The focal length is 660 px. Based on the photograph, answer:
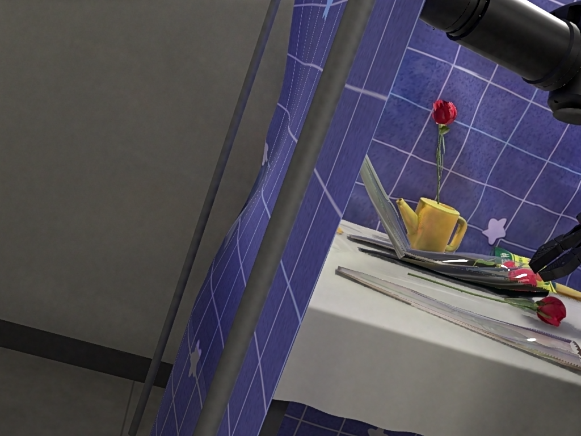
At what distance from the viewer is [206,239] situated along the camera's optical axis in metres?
1.90

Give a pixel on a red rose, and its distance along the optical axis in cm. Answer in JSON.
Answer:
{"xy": [554, 314], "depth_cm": 131.0}

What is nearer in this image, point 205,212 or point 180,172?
point 205,212

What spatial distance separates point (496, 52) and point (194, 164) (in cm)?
113.1

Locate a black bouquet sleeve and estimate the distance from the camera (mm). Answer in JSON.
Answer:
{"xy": [481, 277], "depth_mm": 1389}

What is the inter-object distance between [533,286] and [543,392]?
398 millimetres

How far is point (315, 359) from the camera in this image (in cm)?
98.7

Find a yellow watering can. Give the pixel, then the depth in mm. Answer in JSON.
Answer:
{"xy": [432, 217], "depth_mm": 1496}

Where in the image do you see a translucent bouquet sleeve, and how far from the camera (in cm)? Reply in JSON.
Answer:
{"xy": [392, 222], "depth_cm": 125.2}

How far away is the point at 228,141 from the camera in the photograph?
1.55 meters

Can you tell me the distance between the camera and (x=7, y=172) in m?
1.79

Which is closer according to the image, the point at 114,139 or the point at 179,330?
the point at 114,139

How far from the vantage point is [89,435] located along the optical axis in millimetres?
1684

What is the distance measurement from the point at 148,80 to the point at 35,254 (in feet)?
1.93

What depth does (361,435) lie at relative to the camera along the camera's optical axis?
1758mm

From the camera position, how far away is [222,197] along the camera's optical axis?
1871 mm

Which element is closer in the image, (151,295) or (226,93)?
(226,93)

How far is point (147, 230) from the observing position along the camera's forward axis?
187.6 cm

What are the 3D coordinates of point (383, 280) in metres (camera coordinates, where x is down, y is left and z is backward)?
(0.111, -0.166, -1.175)

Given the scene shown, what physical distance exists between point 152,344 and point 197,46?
2.889 ft

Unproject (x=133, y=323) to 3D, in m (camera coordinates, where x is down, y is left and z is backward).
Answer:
(0.311, 0.463, -1.951)
